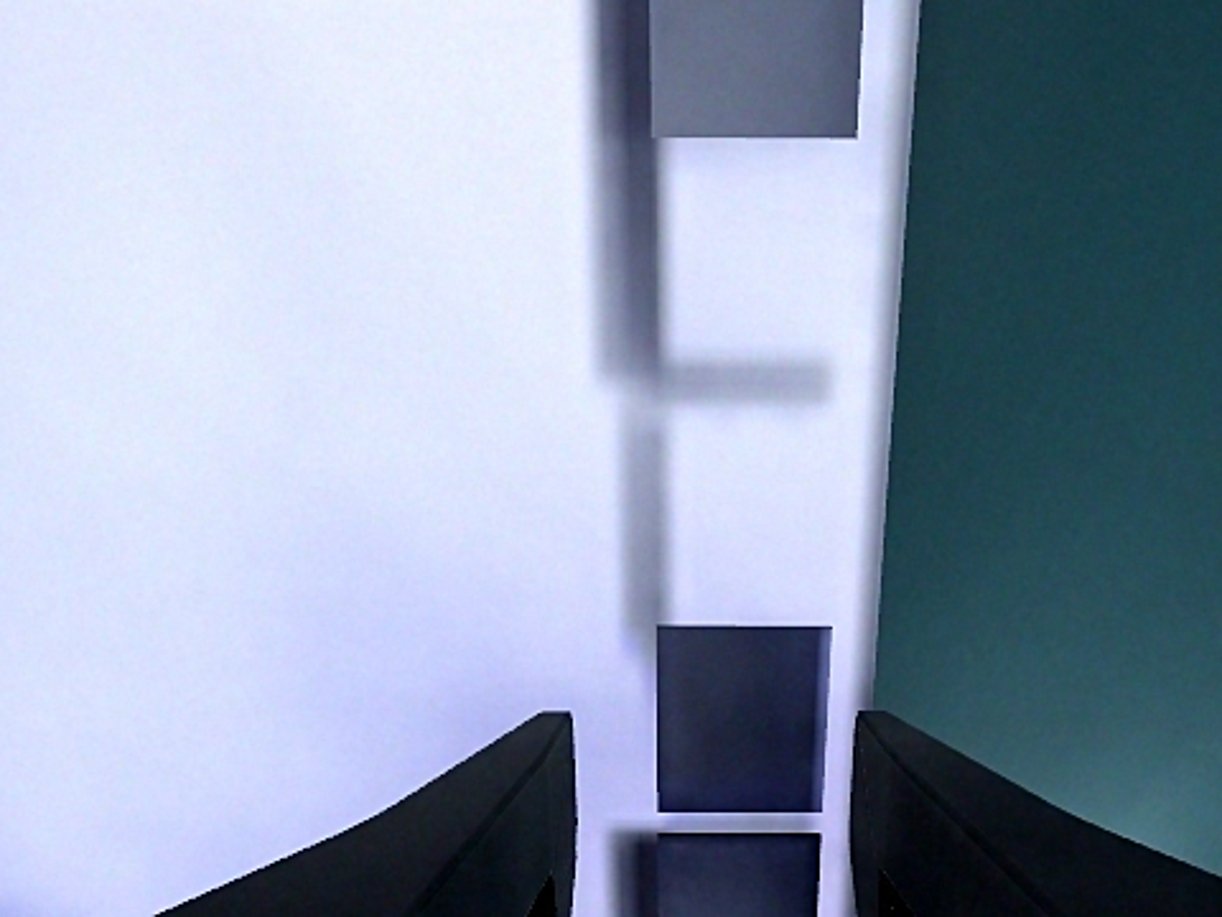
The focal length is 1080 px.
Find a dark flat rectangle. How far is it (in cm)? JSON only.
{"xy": [775, 734], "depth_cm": 10.4}
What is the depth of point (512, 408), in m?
0.094
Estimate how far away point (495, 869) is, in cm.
6.2
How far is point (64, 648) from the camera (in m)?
0.101
